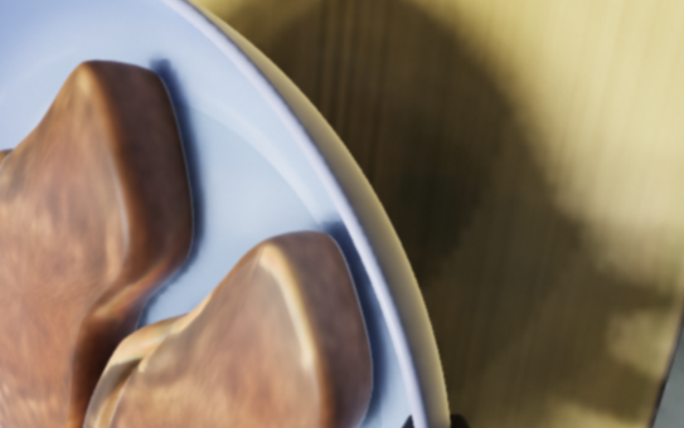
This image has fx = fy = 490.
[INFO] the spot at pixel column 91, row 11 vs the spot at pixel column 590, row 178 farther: the spot at pixel column 91, row 11
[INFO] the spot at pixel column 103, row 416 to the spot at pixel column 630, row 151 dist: 16 cm
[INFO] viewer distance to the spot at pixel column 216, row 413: 12 cm
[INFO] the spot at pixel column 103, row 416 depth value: 14 cm
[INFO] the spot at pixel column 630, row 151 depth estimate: 11 cm
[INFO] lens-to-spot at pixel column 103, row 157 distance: 13 cm
